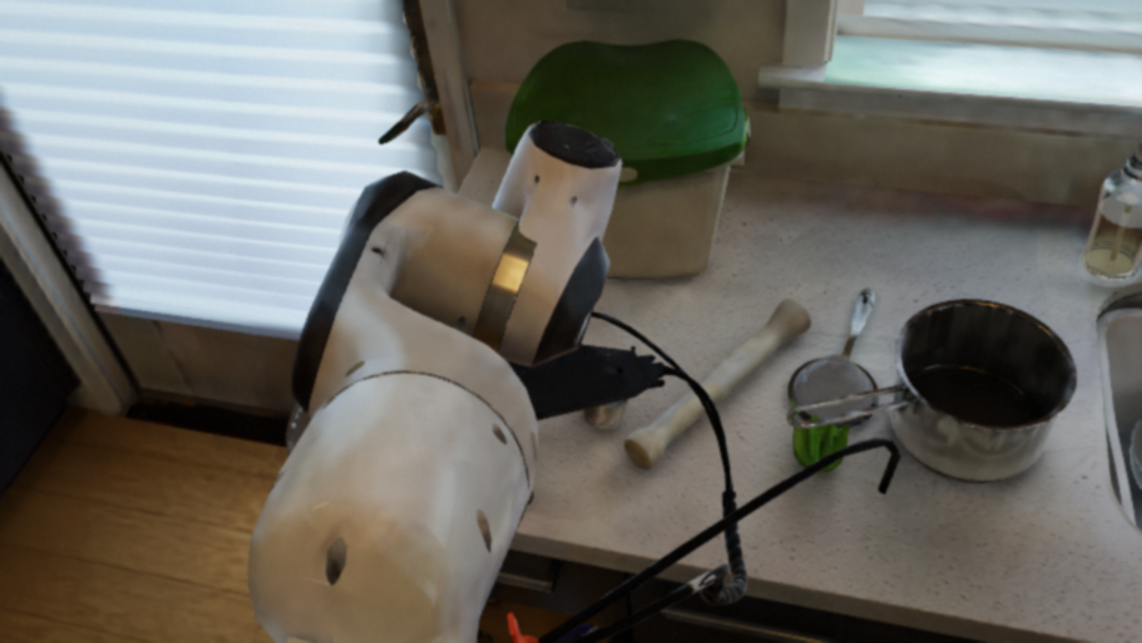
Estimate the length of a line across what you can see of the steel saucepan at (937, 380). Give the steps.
True size ≈ 17.7 cm
Endpoints: (912, 458), (965, 299)
Apparent size = √((965 − 912)² + (458 − 299)²) = 168 px
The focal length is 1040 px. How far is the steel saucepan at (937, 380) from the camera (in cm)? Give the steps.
Distance from the camera = focal length × true size ÷ apparent size = 1040 × 17.7 ÷ 168 = 109.6 cm
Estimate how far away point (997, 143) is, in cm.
130.8
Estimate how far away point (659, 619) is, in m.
1.16
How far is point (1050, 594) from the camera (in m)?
0.97
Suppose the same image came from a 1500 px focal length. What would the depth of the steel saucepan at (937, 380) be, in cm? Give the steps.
Distance from the camera = focal length × true size ÷ apparent size = 1500 × 17.7 ÷ 168 = 158.0 cm
